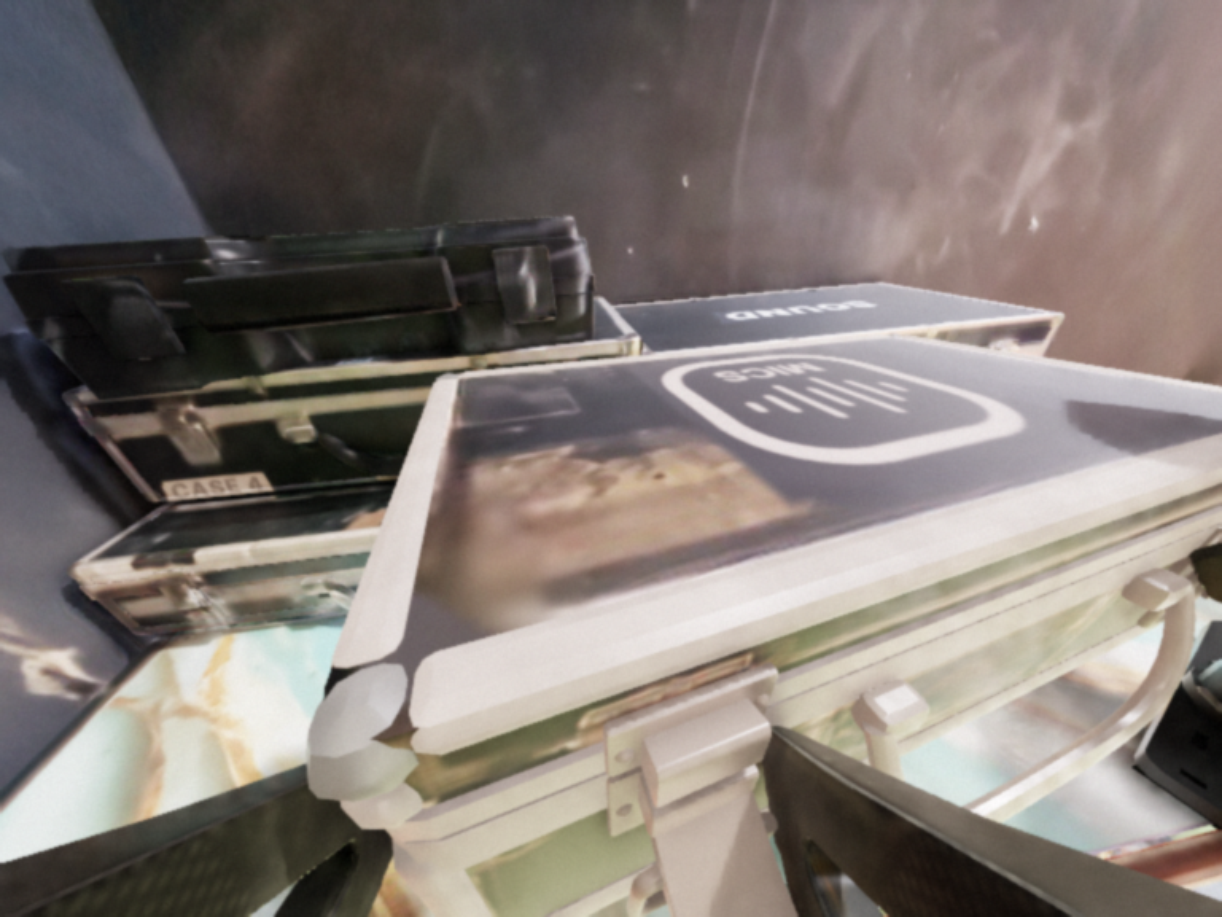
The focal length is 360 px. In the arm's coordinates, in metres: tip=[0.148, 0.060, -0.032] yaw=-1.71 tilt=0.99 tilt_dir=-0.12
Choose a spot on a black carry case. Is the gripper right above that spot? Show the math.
Black carry case: pixel (428, 295)
Going straight down, the gripper lands at: (600, 846)
Error right in the image ~ -0.129 m
Error up in the image ~ 0.268 m
Image right, in the arm's axes = (cos(yaw), sin(yaw)) = (cos(-1.71), sin(-1.71)) = (-0.139, -0.990)
Image up, in the arm's axes = (-sin(yaw), cos(yaw)) = (0.990, -0.139)
Move = error right * image right + error up * image up = -0.129 * (-0.139, -0.990) + 0.268 * (0.990, -0.139) = (0.283, 0.090) m
Goal = tip + move = (0.148, 0.060) + (0.283, 0.090) = (0.431, 0.150) m
Distance to move = sqrt(0.283**2 + 0.090**2) = 0.297 m
Lined up (within 0.02 m)? 0.297 >= 0.02, so no
